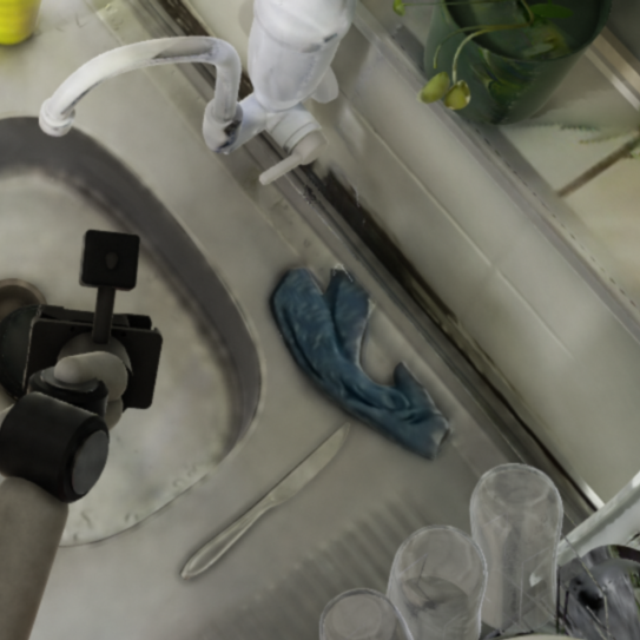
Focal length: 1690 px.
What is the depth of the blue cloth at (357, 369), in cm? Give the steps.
Real span ~ 18.6 cm
Edge pixels: (296, 267), (403, 446)
Span in pixels = sqrt((403 - 296)**2 + (446 - 267)**2) = 209 px
Depth = focal length * real span / span in pixels = 1690 * 18.6 / 209 = 150.4 cm
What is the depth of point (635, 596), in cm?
125.4
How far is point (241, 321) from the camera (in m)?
1.523
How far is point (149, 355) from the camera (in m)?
1.314
